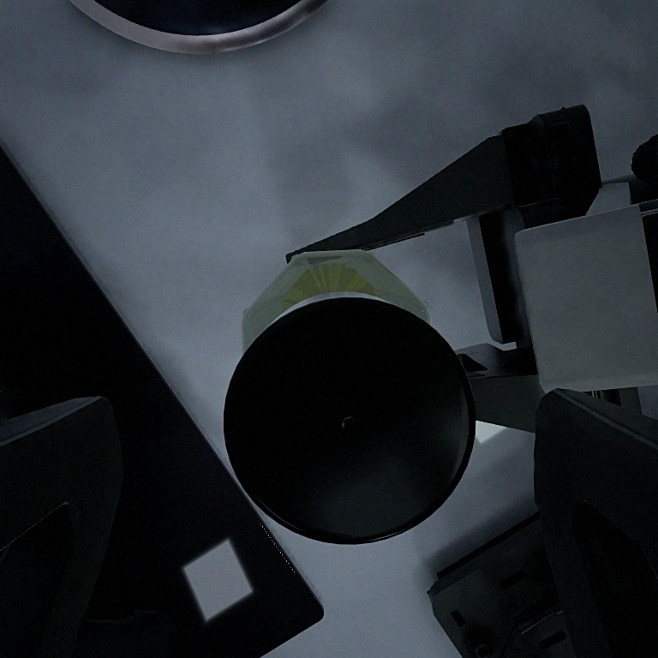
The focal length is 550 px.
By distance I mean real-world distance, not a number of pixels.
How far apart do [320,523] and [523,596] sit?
269 mm

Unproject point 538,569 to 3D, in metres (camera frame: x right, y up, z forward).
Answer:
(0.109, -0.125, 0.285)

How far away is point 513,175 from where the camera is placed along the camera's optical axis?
18.1 cm

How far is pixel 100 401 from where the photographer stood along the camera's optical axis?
7.0 centimetres

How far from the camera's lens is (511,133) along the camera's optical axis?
18.0 centimetres

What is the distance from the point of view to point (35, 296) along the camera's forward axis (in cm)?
29.0

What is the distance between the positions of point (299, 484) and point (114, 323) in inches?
9.92

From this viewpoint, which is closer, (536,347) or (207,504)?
(536,347)

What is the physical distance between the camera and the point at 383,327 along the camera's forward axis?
0.209 ft

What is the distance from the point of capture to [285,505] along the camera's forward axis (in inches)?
2.59

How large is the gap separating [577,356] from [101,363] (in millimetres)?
254

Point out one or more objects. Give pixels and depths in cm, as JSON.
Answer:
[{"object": "cylinder", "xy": [309, 434], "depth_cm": 6.5}]

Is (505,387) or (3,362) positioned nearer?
(505,387)

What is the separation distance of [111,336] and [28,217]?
0.07 m

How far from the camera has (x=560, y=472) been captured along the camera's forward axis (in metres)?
0.07

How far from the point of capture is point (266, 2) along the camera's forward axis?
269 millimetres

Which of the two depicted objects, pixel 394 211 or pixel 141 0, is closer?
pixel 394 211

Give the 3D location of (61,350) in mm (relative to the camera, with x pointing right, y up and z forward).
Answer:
(-143, -12, 293)
